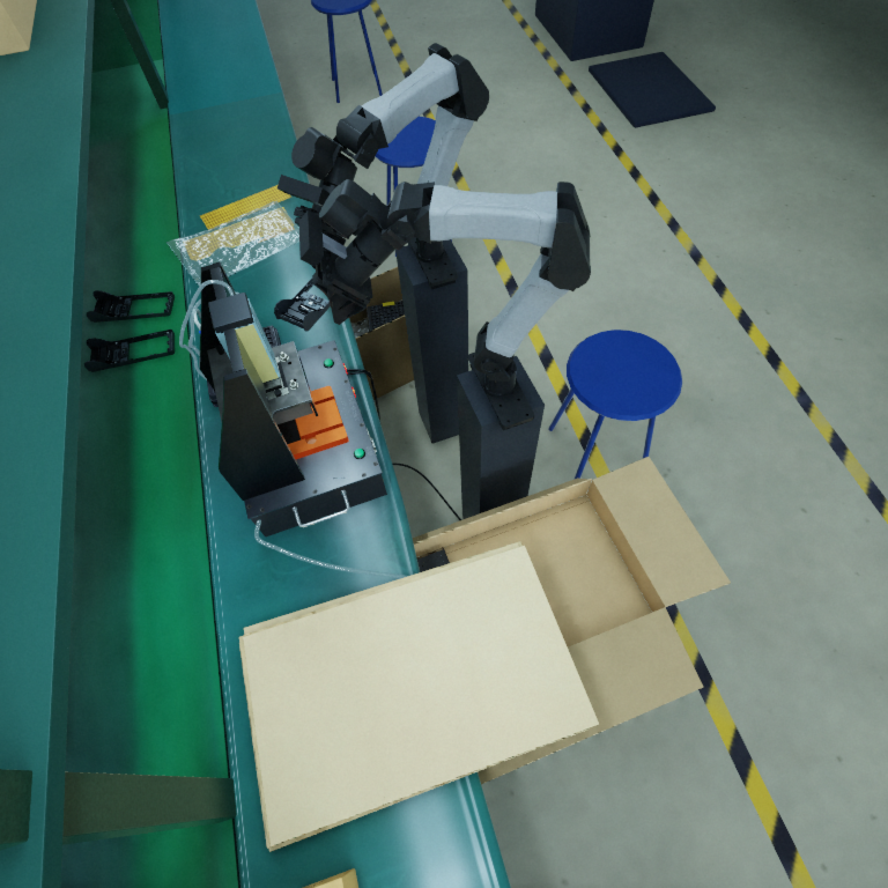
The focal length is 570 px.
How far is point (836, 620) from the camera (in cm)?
164.1
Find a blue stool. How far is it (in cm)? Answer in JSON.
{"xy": [594, 368], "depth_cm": 159.1}
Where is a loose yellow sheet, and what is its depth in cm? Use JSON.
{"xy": [212, 216], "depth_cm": 153.0}
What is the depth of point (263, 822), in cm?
82.5
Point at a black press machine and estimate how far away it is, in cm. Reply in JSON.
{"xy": [300, 424], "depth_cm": 103.0}
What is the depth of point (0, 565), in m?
0.558
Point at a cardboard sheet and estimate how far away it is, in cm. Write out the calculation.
Pixel: (390, 733)
Edge pixels: (256, 741), (559, 629)
Span in pixels = √((559 − 256)² + (741 − 629)²) = 323 px
Real span ≈ 48.5 cm
Distance from the camera = focal length × real span / span in pixels = 570 × 48.5 / 323 = 85.6 cm
